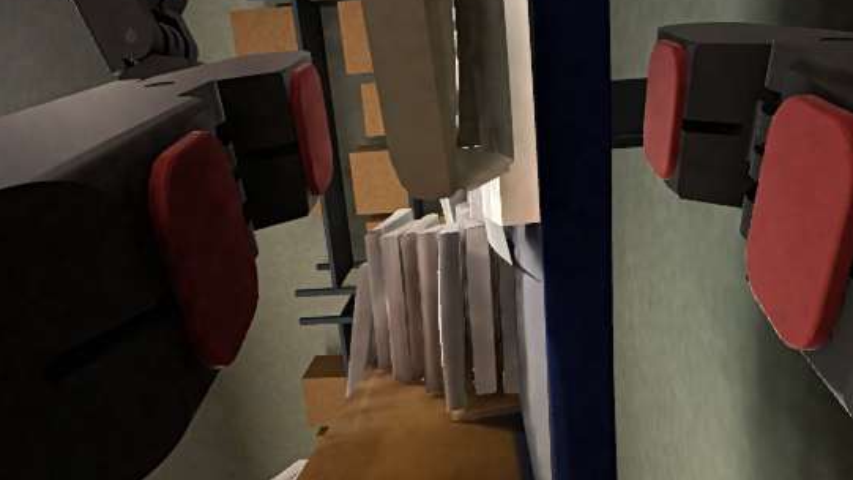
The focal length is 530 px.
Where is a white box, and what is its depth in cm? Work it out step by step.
Location: (393, 307)
Edge pixels: (392, 371), (399, 227)
Size in pixels = sqrt((399 - 392)**2 + (371 - 227)**2) = 144 px
True size ~ 13.9 cm
Distance = focal length * true size / size in pixels = 530 * 13.9 / 144 = 51.2 cm
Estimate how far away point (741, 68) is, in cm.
11.6
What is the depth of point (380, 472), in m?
0.334
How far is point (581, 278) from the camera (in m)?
0.231
